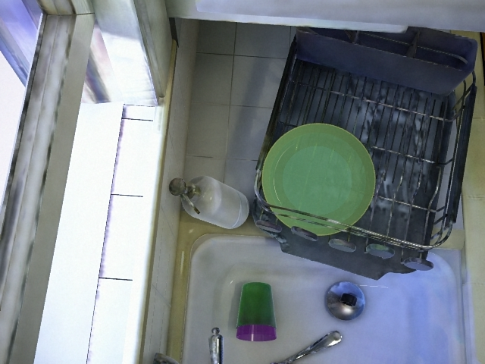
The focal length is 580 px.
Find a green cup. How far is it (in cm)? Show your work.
Location: (261, 309)
Opposite edges: (256, 282), (256, 324)
Size in pixels = 324 - 282 = 42 px
Real size: about 8.1 cm
Depth = focal length * real size / size in pixels = 580 * 8.1 / 42 = 111.9 cm
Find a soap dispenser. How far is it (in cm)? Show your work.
Location: (220, 202)
Opposite edges: (207, 222), (225, 184)
Size in pixels = sqrt((225 - 207)^2 + (222 - 184)^2) = 42 px
Real size: about 6.7 cm
Depth = focal length * real size / size in pixels = 580 * 6.7 / 42 = 92.5 cm
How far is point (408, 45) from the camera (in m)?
1.04
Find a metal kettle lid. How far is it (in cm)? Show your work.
Location: (349, 294)
Opposite edges: (326, 301), (365, 301)
Size in pixels = 365 - 326 = 39 px
Real size: about 7.6 cm
Depth = focal length * real size / size in pixels = 580 * 7.6 / 39 = 113.0 cm
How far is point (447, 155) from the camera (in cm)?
108.7
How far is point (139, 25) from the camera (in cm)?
62.0
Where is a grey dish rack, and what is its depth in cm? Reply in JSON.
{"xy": [398, 117], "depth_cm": 109.6}
